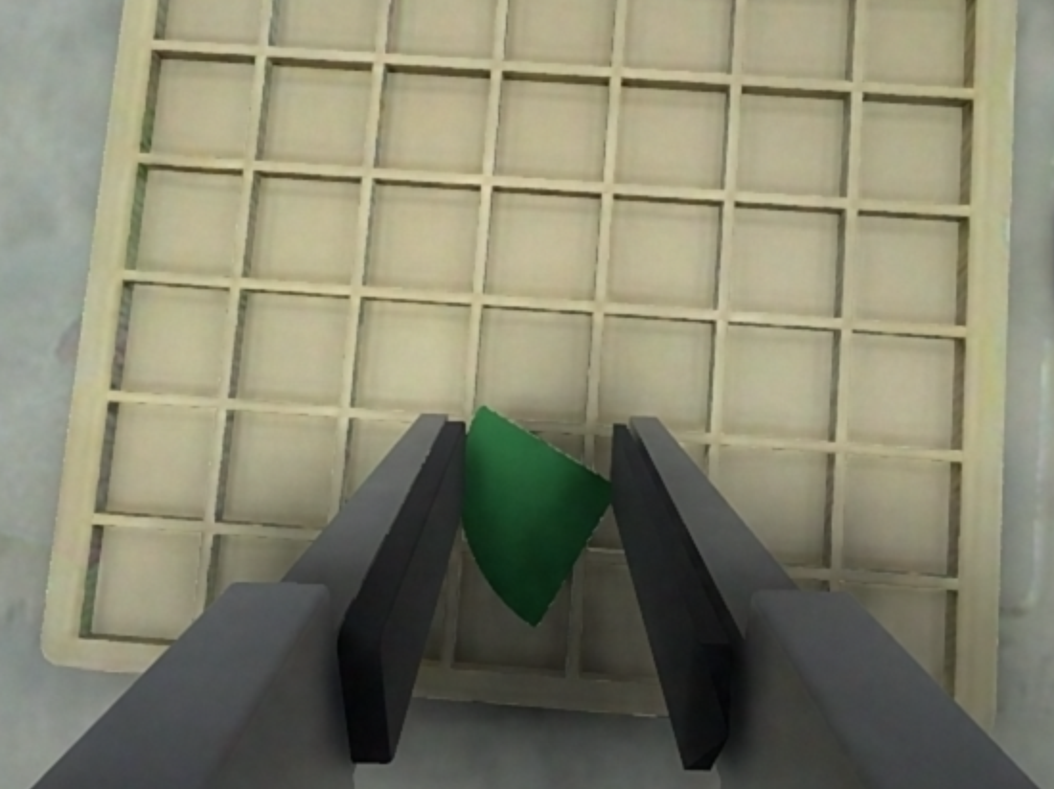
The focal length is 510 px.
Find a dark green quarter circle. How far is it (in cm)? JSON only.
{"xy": [533, 546], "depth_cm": 7.7}
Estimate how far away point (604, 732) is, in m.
0.123
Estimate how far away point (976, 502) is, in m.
0.117
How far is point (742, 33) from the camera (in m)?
0.125
